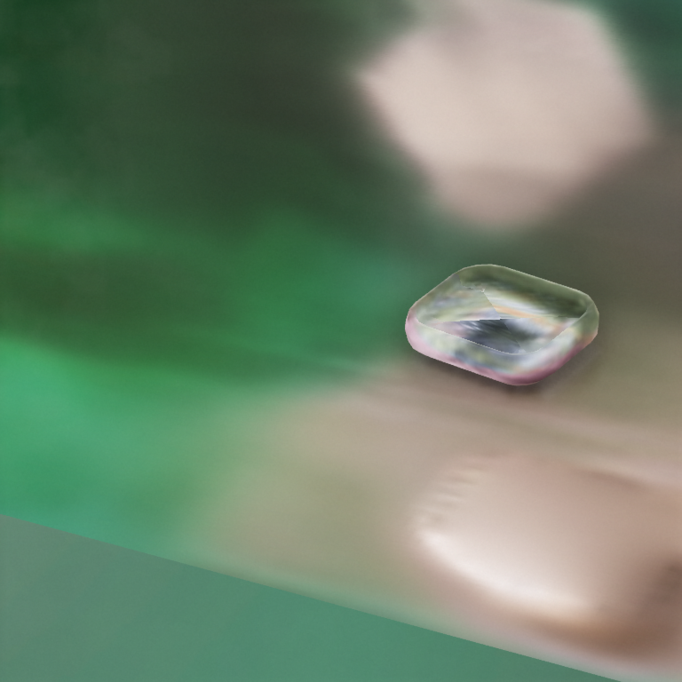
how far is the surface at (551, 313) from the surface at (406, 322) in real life 38 mm
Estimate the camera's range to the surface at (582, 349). 669 mm
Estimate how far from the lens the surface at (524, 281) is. 688 mm
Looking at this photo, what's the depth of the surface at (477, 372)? 664 mm
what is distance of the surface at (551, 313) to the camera 677 mm
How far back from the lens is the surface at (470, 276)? 694 mm
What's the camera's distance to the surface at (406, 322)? 678 mm
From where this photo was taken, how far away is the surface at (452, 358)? 667 mm
